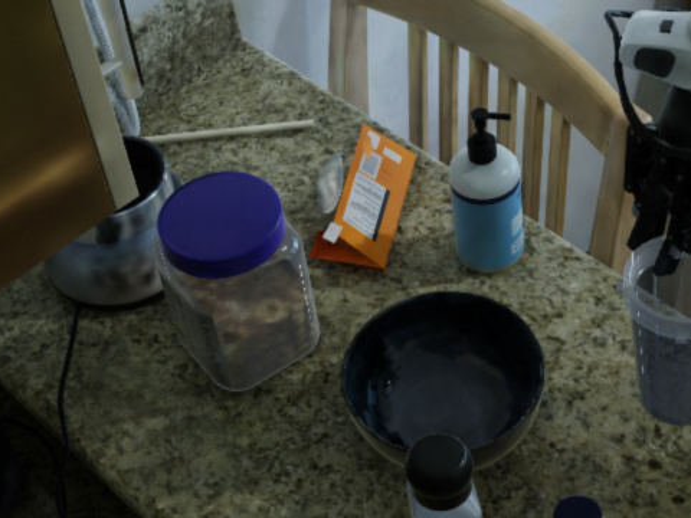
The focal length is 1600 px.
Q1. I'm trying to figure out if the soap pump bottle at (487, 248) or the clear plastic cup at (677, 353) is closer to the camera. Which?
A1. clear plastic cup

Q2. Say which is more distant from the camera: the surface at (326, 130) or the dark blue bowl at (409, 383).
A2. surface at (326, 130)

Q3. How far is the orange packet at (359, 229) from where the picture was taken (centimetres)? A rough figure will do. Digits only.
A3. 161

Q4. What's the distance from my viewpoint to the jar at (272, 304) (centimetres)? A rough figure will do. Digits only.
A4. 146

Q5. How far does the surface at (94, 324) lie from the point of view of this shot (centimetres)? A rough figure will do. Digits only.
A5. 160

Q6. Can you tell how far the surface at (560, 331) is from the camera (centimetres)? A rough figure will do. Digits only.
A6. 152

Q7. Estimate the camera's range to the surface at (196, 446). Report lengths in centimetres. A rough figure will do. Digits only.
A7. 148

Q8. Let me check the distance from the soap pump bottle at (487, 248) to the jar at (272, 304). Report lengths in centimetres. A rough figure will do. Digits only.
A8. 23

